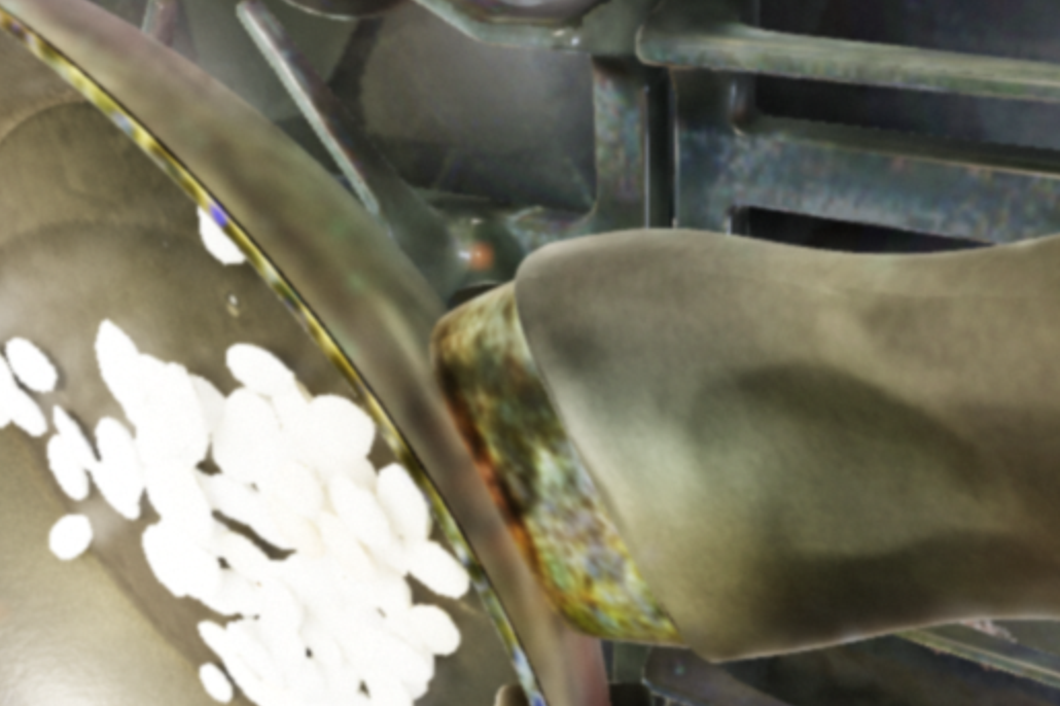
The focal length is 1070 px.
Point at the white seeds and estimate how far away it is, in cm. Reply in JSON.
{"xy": [324, 460], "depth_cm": 16.9}
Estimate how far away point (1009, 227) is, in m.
0.224
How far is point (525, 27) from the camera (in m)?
0.226
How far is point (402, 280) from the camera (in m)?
0.114
